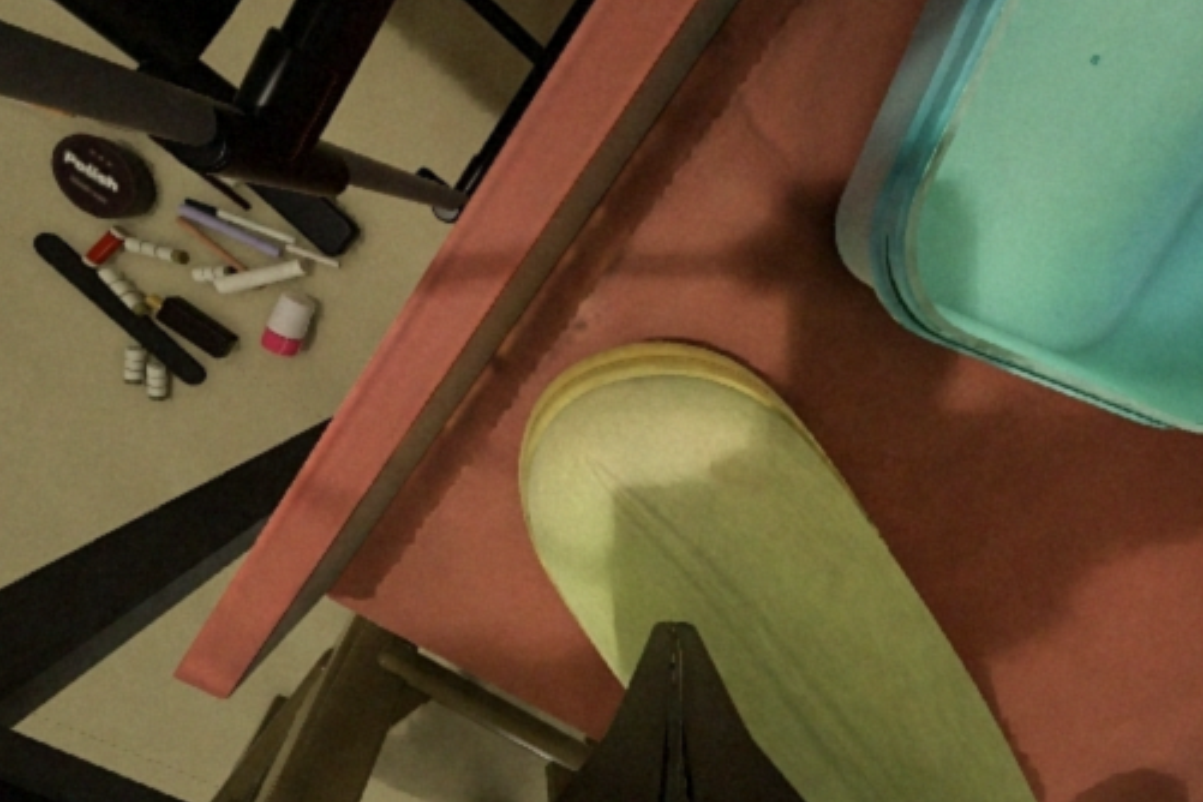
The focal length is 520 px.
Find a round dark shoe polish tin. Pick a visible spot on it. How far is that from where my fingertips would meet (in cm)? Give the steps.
Where the fingertips would meet: pixel (669, 655), depth ≈ 9.5 cm
Round dark shoe polish tin: pixel (80, 157), depth ≈ 46.7 cm
Forward = object depth − fingertip depth = 46.7 − 9.5 = 37.2 cm
Right of the fingertips ≈ -52.7 cm
Down from the fingertips ≈ -29.4 cm
Total distance = √(forward² + right² + down²) = √(37.2² + (-52.7)² + (-29.4)²) = 70.9 cm
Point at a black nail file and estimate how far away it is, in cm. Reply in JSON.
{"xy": [116, 306], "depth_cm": 52.6}
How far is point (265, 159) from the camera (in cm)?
15.7
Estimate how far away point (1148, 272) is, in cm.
16.4
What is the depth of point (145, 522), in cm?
30.4
